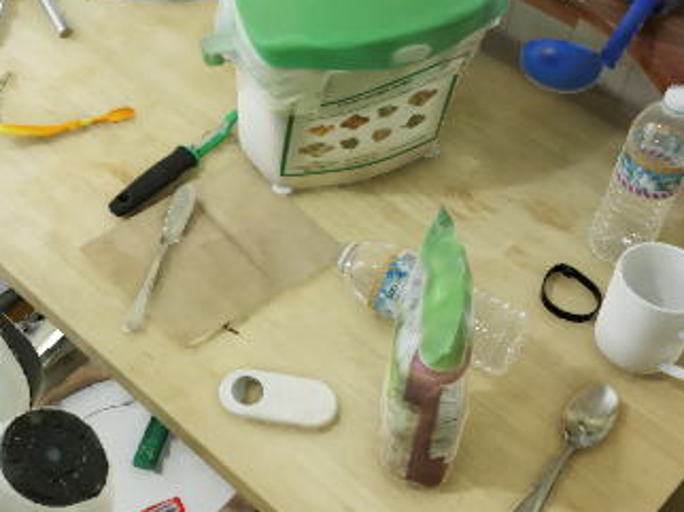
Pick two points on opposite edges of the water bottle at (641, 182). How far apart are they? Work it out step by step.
True size ≈ 6.0 cm
Edges: (614, 169), (675, 199)
Size in the image = √((675 − 614)² + (199 − 169)²) = 68 px
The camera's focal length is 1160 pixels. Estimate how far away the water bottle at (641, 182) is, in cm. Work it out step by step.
Depth = focal length × true size ÷ size in the image = 1160 × 6.0 ÷ 68 = 102.4 cm
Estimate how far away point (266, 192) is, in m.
1.196
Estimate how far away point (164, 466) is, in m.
1.192
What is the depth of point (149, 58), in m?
1.346
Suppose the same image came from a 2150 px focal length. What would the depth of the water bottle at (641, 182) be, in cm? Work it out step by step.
Depth = focal length × true size ÷ size in the image = 2150 × 6.0 ÷ 68 = 189.7 cm
